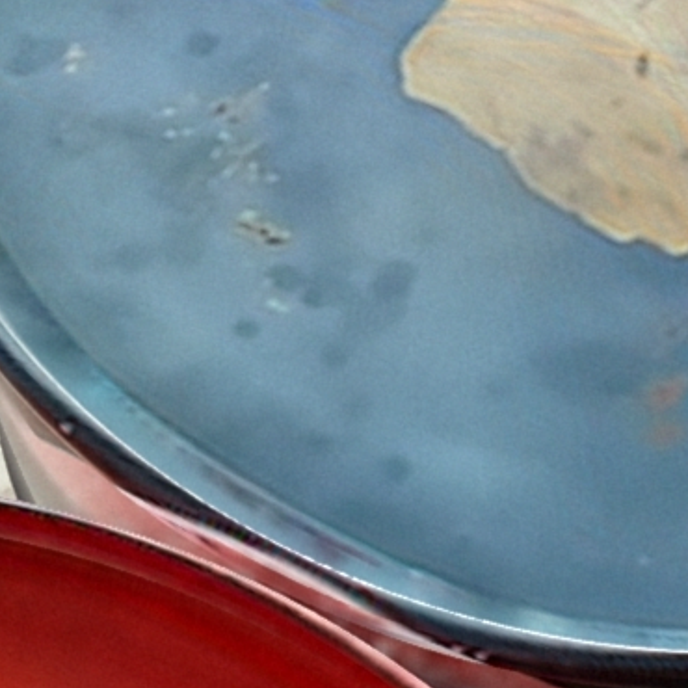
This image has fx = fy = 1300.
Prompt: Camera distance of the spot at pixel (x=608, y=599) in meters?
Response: Approx. 0.397 m

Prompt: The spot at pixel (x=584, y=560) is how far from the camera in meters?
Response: Approx. 0.403 m

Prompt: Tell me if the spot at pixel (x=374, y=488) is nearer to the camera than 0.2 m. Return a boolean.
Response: False

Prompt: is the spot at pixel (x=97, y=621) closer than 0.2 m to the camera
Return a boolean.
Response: False

